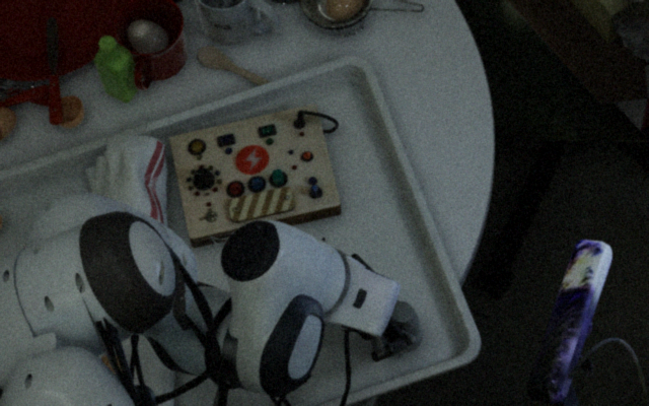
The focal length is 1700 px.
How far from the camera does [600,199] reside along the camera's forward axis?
2948 mm

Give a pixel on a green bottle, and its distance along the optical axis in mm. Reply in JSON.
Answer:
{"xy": [118, 79], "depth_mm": 2195}

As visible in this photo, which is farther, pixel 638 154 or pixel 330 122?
pixel 638 154

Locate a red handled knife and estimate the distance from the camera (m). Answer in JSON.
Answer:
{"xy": [53, 107], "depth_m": 2.220}

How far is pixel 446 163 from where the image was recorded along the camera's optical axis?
218.9cm

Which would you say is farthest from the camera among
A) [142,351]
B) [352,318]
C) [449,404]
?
[449,404]

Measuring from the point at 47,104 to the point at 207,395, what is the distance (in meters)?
0.464

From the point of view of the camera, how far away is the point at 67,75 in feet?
7.485

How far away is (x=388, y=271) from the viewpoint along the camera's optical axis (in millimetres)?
2127

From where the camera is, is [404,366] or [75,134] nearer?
[404,366]

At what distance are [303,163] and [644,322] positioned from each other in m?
0.922

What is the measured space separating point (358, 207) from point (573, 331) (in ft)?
1.907

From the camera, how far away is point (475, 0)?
8.436 feet

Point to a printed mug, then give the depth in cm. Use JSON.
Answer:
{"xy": [226, 27], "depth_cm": 223.6}

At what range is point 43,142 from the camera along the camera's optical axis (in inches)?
88.27

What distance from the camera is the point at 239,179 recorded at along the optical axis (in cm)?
216.1

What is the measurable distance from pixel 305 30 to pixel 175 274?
2.927 feet

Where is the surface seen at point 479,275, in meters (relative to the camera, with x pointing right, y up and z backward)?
(0.259, -0.121, -2.853)

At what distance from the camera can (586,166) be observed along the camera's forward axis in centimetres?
297.6

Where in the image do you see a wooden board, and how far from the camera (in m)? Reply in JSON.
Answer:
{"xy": [220, 200], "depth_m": 2.150}

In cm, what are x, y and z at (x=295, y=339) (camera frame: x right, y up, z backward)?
(-3.0, -14.1, -175.7)
